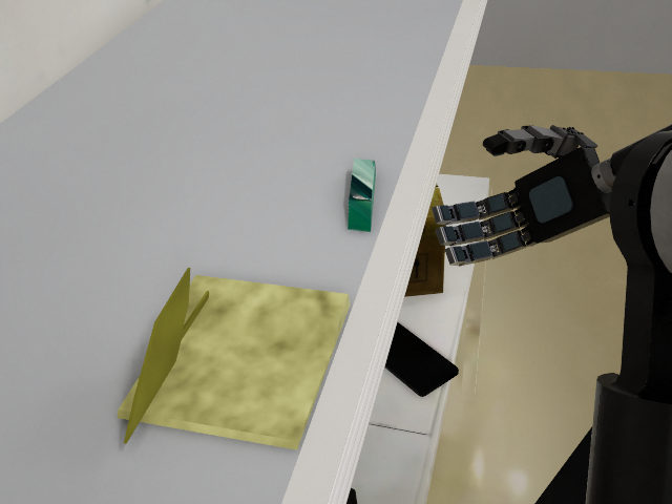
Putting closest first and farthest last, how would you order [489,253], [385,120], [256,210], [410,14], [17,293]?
[17,293]
[256,210]
[385,120]
[410,14]
[489,253]

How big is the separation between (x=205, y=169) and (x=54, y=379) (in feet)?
0.924

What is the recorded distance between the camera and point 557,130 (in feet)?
3.394

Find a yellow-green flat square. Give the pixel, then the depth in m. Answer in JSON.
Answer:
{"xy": [263, 347], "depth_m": 0.502}

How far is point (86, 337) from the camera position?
52.6cm

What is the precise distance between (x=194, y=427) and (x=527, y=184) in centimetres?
75.9

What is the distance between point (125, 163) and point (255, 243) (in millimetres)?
207

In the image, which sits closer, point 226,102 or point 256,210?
point 256,210

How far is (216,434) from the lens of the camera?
44.6 cm

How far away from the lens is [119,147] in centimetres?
75.9

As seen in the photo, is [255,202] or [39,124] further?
[39,124]

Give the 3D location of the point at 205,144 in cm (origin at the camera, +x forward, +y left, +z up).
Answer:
(75.4, 13.5, 11.1)

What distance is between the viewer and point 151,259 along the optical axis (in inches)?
23.51

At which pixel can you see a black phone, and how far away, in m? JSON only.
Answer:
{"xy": [415, 373], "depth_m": 1.124}

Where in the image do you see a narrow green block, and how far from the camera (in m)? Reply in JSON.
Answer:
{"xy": [360, 176], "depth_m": 0.657}

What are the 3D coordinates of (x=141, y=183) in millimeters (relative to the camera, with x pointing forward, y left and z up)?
(697, 187, 66)

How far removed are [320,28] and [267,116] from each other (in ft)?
0.880

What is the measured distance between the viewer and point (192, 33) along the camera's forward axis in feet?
3.355

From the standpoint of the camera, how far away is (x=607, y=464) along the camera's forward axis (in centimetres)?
44.2

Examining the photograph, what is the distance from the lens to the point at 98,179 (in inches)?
27.90
